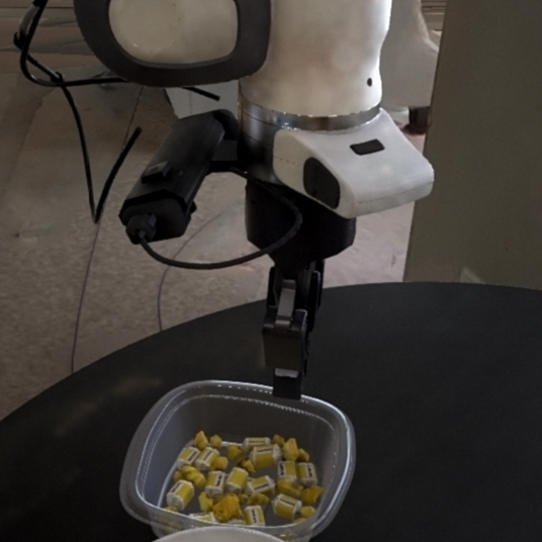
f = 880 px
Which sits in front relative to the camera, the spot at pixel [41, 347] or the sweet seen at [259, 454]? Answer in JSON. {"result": "sweet seen at [259, 454]"}
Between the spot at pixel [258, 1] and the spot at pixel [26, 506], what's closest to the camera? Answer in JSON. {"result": "spot at pixel [258, 1]"}
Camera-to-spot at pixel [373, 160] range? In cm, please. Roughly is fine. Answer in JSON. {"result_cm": 50}
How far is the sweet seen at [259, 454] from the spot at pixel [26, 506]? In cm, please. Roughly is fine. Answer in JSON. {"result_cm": 19}
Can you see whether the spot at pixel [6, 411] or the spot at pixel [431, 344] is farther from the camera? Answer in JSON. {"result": "spot at pixel [6, 411]"}
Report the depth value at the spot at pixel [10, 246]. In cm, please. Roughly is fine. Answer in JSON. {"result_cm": 247}
